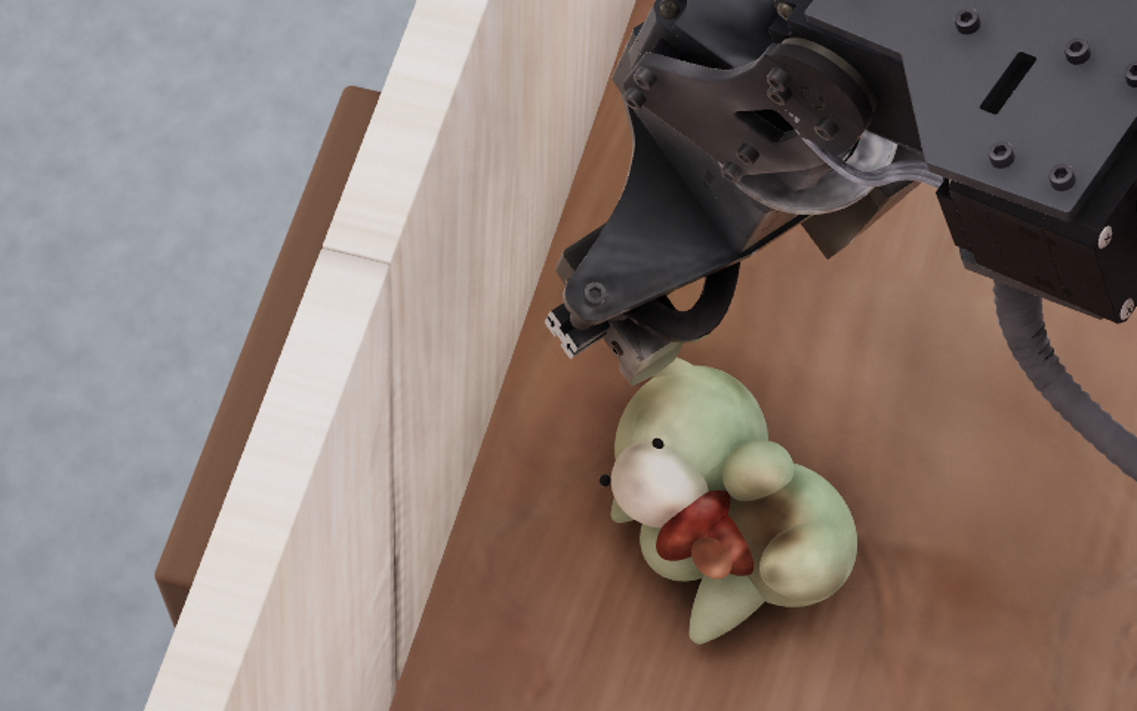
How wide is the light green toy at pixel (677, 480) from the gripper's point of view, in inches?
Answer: Probably around 1.7 in.
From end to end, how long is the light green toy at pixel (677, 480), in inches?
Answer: It measures roughly 2.5 in.
